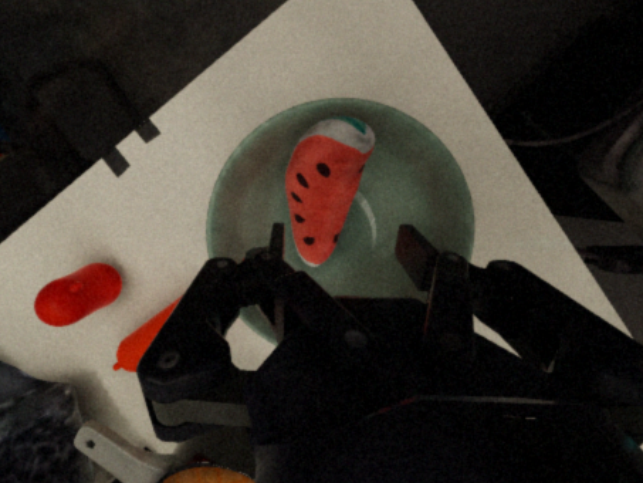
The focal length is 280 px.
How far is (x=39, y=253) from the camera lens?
243mm

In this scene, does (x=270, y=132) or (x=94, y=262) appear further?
(x=94, y=262)

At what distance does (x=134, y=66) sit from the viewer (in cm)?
86.2

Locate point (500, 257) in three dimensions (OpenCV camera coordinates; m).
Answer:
(0.160, 0.011, 0.282)

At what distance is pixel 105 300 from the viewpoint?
235 mm

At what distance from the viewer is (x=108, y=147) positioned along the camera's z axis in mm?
909

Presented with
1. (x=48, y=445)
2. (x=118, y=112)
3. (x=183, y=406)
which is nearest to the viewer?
(x=183, y=406)

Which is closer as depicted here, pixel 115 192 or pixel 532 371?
pixel 532 371

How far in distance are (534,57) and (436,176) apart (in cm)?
117.2

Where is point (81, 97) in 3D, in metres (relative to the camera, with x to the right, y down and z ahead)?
(-0.895, -0.539, 0.865)

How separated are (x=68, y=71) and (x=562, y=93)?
5.199 ft

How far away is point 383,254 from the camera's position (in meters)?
0.246

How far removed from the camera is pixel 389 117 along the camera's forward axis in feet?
0.547

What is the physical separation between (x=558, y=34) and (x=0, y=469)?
5.124ft

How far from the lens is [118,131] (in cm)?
90.1

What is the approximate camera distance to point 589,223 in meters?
1.120

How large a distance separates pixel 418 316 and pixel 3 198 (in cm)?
95.3

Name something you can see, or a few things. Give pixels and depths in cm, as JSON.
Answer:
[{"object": "watermelon slice toy", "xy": [331, 176], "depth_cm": 16.5}, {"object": "red toy vegetable", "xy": [73, 306], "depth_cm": 20.2}]
